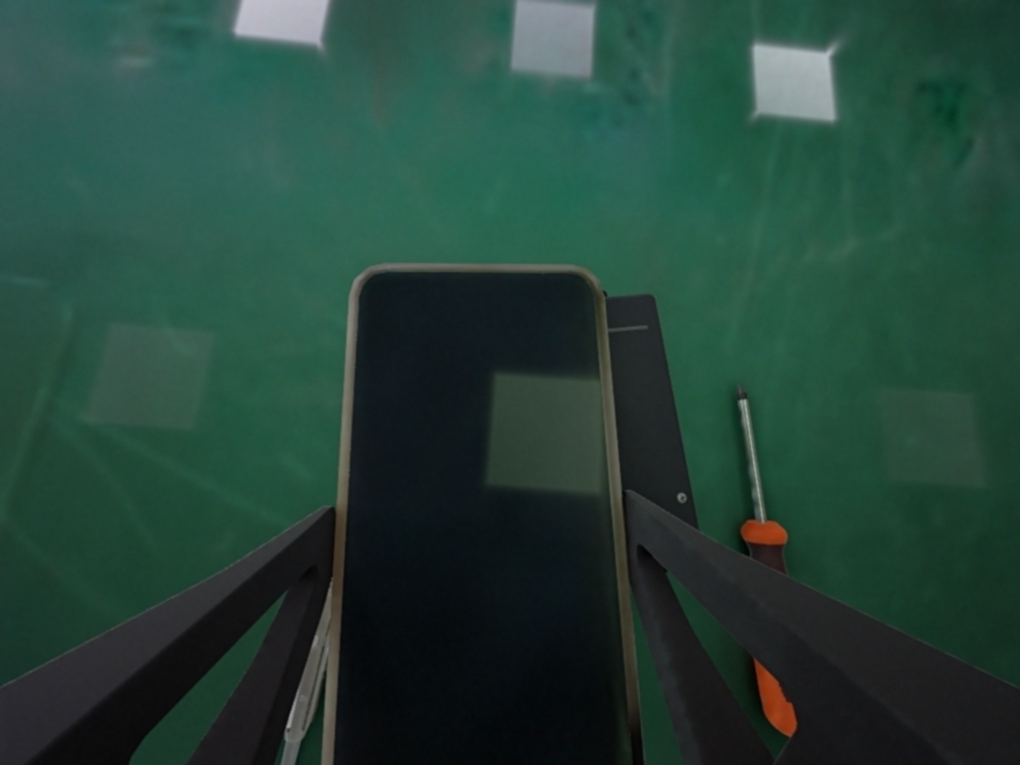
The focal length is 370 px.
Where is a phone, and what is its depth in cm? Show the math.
Pixel: (489, 490)
Endpoints: (336, 513), (623, 513)
Size in the image = 623 - 336 = 287 px
Real size: about 8.0 cm
Distance from the camera = focal length * real size / size in the image = 370 * 8.0 / 287 = 10.3 cm
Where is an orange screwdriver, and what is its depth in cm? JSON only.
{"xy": [759, 538], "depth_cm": 18.4}
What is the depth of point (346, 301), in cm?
21.3
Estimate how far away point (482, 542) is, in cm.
10.2
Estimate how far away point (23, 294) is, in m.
0.205
